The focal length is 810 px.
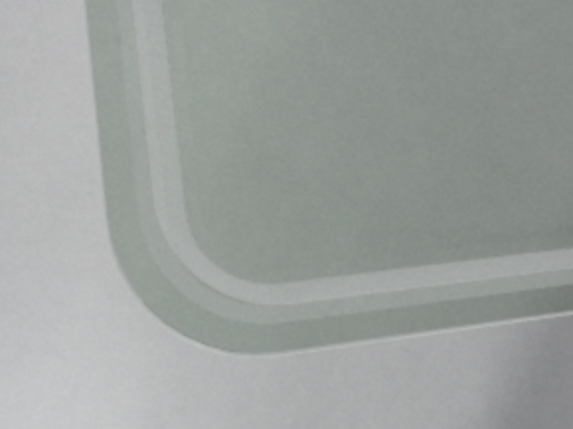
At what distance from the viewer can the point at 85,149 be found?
6.84 inches

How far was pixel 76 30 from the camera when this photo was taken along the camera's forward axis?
177mm

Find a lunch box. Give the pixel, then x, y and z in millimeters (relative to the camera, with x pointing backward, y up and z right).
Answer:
[518,60], at (-183, 35, 53)

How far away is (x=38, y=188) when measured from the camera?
0.563ft

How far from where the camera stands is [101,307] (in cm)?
17.0

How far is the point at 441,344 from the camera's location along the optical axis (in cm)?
17.6

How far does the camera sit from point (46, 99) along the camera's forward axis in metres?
0.17

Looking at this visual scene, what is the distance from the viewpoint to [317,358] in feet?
0.57

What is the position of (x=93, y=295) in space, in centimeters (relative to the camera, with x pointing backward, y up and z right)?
(-17.0, -1.7, -3.9)

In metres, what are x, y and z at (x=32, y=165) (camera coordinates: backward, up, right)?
(-0.172, 0.010, -0.051)

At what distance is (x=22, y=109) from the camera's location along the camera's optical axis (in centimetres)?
17.4

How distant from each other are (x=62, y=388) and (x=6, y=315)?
0.71 inches
